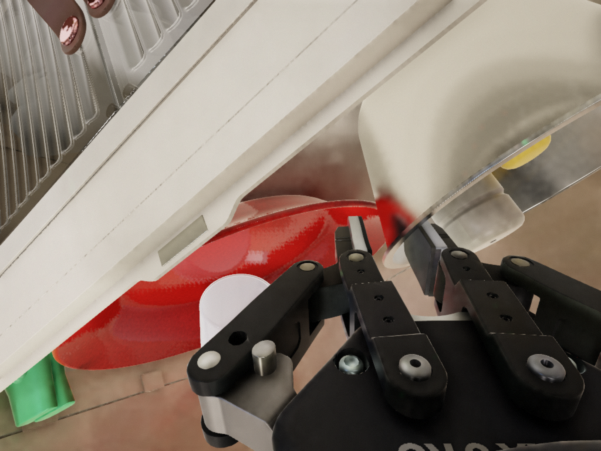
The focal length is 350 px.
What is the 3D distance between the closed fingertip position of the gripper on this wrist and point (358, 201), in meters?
0.034

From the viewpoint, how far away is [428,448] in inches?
2.53

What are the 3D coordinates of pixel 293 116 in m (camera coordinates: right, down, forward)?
(-0.002, -0.033, 0.105)

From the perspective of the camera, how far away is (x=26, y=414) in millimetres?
214

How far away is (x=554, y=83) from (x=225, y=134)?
0.339ft

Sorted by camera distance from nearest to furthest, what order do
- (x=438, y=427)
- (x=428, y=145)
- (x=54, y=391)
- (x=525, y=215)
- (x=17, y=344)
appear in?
(x=438, y=427) → (x=428, y=145) → (x=17, y=344) → (x=54, y=391) → (x=525, y=215)

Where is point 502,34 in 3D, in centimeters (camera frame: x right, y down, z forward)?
(7.1, -6.7, 12.2)

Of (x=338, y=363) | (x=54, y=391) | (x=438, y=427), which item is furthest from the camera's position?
(x=54, y=391)

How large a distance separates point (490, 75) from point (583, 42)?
2.6cm

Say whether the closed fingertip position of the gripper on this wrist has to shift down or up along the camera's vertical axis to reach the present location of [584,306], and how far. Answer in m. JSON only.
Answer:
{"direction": "down", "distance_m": 0.017}

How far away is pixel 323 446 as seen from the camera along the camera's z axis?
2.58 inches

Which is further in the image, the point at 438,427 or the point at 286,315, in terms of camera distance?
the point at 286,315

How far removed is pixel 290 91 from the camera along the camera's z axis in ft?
0.342

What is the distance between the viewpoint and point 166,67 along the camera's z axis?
0.135 m

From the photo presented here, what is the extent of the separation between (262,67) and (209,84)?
2.3 cm

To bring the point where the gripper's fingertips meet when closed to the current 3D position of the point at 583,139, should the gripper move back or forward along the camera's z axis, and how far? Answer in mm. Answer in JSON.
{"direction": "forward", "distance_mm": 24}

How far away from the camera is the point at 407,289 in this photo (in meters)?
0.357

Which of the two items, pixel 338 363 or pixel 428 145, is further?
pixel 428 145

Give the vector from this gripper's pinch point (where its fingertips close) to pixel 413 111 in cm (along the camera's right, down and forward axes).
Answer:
(0.5, -5.0, -3.3)

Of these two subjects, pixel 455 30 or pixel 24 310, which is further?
pixel 24 310

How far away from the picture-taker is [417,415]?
2.64 inches

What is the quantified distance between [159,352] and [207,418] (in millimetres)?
269

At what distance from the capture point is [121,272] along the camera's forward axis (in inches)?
5.67

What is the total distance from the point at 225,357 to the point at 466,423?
0.055m

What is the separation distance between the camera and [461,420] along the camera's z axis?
6.9 centimetres

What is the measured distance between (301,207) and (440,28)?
0.098 meters

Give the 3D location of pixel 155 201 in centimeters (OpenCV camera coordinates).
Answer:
(-5.4, -0.9, 12.9)
